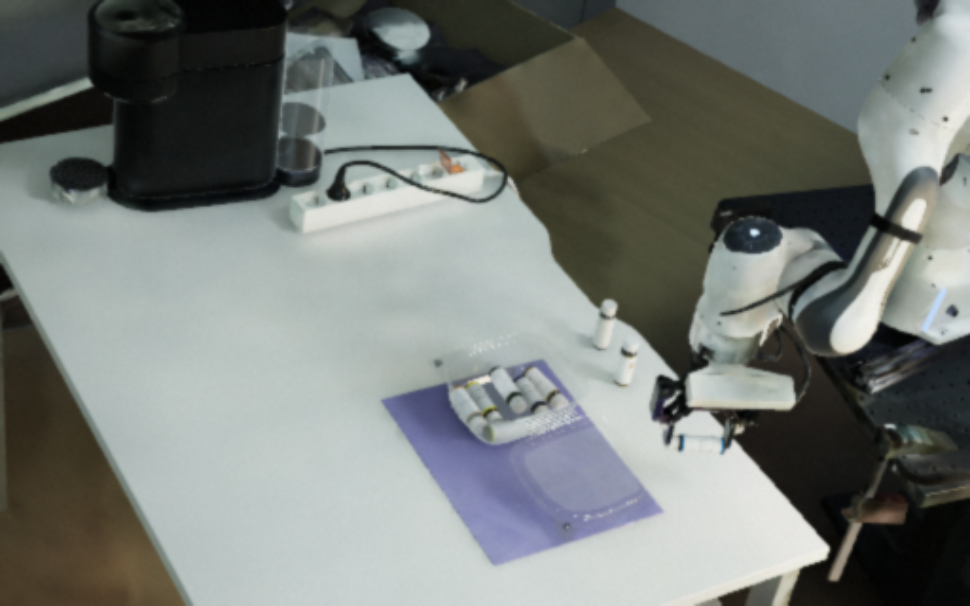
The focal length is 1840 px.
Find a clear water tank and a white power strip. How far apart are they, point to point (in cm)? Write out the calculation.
Clear water tank: at (305, 108), depth: about 278.0 cm
White power strip: at (315, 216), depth: about 277.1 cm
Gap across the image: about 16.4 cm
Depth gap = 278.0 - 277.1 = 0.9 cm
Total distance = sqrt(gap across the image^2 + depth gap^2) = sqrt(16.4^2 + 0.9^2) = 16.4 cm
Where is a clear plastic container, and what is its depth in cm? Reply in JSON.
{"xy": [556, 451], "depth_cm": 241.4}
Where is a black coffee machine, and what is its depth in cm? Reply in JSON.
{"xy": [179, 105], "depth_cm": 268.6}
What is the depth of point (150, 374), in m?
2.49
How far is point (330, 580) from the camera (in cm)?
224.2
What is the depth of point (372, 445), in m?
2.44
